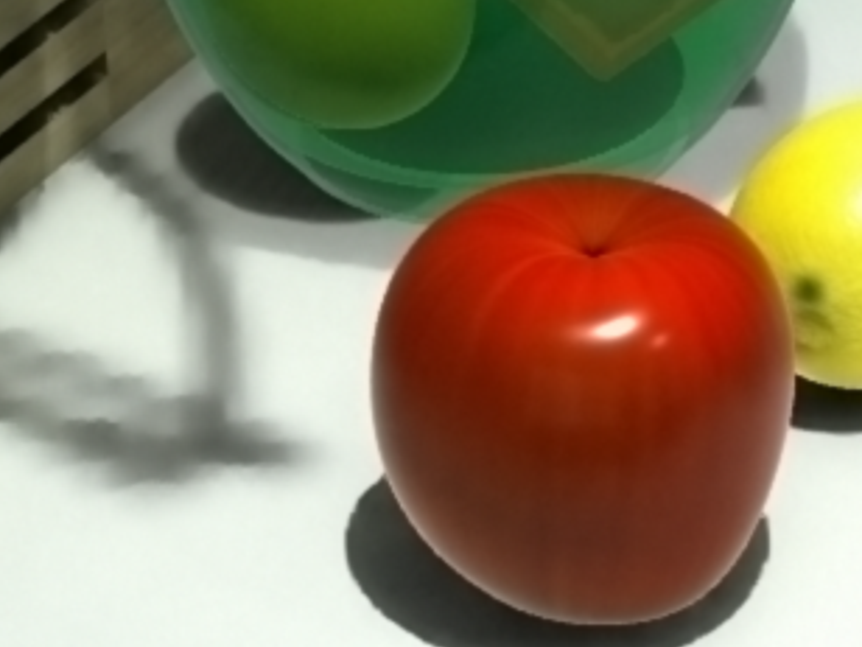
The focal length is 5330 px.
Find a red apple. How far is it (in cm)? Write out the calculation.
Position in the image: (496, 373)
Opposite edges: (582, 173), (582, 624)
Apparent size = 624 - 173 = 451 px
True size ~ 8.1 cm
Distance from the camera = focal length * true size / apparent size = 5330 * 8.1 / 451 = 95.7 cm
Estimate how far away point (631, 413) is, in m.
0.912
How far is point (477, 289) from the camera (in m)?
0.924
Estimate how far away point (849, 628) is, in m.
0.957
